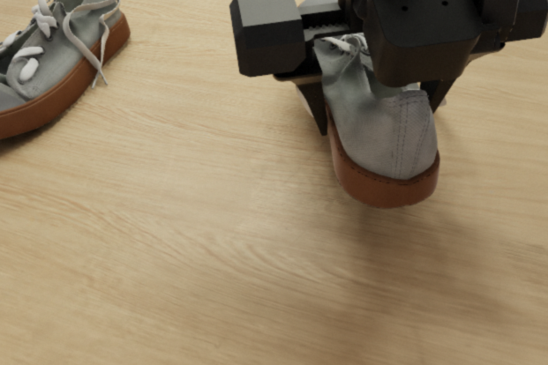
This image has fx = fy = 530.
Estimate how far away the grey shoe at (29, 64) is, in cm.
48.4
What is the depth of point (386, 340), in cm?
31.1
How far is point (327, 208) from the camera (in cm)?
39.6
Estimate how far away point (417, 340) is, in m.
0.31
